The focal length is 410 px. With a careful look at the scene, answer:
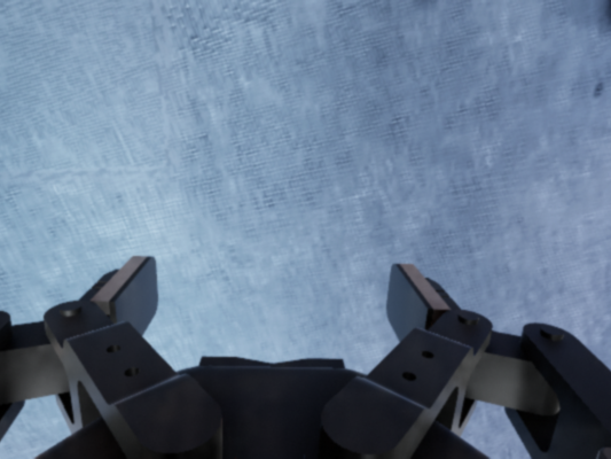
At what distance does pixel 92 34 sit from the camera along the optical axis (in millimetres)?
201

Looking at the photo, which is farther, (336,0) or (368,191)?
(368,191)

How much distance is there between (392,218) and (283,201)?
0.205 feet

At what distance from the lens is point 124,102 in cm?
21.0

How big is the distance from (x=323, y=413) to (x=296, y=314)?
189 millimetres

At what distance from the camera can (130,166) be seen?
21.9cm

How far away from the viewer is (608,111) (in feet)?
0.734

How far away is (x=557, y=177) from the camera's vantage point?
0.763 ft

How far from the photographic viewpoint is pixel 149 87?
20.9cm

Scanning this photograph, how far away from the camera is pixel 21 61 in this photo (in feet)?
0.663

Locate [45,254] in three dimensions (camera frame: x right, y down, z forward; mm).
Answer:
(-149, 14, 231)

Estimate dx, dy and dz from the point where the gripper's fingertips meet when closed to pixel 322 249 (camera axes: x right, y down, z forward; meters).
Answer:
(0.022, -0.007, 0.083)

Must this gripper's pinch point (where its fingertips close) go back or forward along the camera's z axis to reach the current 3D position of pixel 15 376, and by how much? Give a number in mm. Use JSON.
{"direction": "back", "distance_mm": 61}

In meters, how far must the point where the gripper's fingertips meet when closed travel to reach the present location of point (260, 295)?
0.093

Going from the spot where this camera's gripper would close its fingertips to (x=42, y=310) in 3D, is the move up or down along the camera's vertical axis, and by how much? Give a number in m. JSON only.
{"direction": "down", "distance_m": 0.030}

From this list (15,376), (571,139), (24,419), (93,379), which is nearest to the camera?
(93,379)

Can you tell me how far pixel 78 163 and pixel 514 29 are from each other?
9.31 inches

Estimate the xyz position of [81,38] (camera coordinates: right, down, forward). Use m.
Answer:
(-0.111, -0.095, 0.201)

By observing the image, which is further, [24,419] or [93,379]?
[24,419]

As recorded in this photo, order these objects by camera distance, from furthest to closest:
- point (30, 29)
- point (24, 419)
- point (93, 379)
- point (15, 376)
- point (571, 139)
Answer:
point (24, 419), point (571, 139), point (30, 29), point (15, 376), point (93, 379)

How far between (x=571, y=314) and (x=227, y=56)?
25.2 centimetres

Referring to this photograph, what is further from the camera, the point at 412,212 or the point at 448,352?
the point at 412,212

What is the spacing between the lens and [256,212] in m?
0.230

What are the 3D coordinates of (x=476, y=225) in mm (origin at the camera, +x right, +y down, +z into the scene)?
(98, -2, 238)

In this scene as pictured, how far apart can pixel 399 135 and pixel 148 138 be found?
134 mm

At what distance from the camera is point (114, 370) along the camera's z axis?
0.072 meters

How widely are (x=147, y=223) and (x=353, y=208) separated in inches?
4.58
